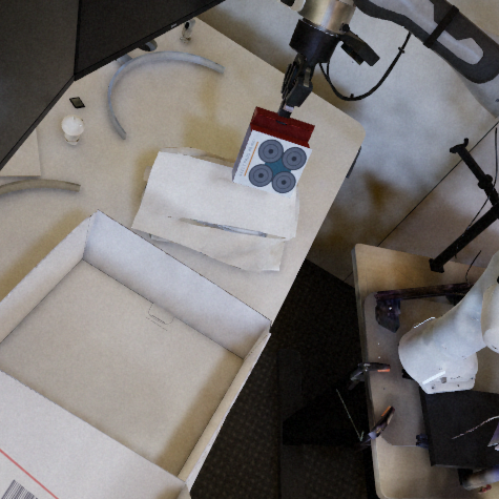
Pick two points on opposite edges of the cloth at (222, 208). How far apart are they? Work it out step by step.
Real size ≈ 33.4 cm
Endpoints: (148, 180), (295, 235)
Apparent size = sqrt((295 - 148)^2 + (235 - 180)^2) = 157 px
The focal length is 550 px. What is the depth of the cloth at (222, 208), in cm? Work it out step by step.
Distance from the camera = focal length * real size / apparent size = 550 * 33.4 / 157 = 117.0 cm
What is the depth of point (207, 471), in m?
1.882
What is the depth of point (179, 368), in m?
1.053
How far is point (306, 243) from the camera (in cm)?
135.4
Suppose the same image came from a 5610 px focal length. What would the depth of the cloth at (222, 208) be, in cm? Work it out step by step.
Distance from the camera = focal length * real size / apparent size = 5610 * 33.4 / 157 = 1193.5 cm
